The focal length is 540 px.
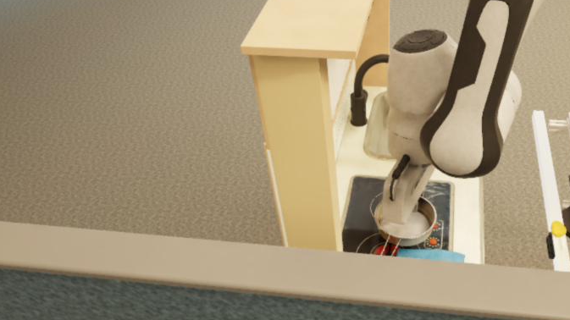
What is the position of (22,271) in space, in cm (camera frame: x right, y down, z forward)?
(-20.7, 9.1, 46.3)

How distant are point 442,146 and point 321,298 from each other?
0.304 metres

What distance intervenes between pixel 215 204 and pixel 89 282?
1.577m

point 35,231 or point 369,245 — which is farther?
point 369,245

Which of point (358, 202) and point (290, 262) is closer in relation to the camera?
point (290, 262)

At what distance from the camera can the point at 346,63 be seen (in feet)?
2.456

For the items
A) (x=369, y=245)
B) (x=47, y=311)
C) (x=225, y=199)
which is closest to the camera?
(x=47, y=311)

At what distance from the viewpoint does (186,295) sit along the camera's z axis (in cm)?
43.5

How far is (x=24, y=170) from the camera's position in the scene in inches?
91.30

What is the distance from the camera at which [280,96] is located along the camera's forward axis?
589mm

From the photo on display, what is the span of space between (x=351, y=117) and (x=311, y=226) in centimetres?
48.7

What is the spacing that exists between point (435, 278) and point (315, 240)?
34.6cm

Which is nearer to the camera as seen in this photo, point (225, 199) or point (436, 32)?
point (436, 32)

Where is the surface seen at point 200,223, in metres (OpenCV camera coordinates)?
(-0.291, 0.226, 1.962)

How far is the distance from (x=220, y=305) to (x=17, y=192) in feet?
6.616

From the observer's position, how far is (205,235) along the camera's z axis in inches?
75.20

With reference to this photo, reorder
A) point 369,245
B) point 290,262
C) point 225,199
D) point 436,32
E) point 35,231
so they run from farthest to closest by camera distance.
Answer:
1. point 225,199
2. point 369,245
3. point 436,32
4. point 35,231
5. point 290,262

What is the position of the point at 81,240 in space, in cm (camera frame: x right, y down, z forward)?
(-16.2, 6.6, 46.5)

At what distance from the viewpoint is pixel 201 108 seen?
99.28 inches

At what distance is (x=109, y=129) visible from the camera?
97.34 inches

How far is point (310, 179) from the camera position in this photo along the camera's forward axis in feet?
2.140

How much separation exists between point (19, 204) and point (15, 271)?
185.7 centimetres

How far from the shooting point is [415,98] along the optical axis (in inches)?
27.81
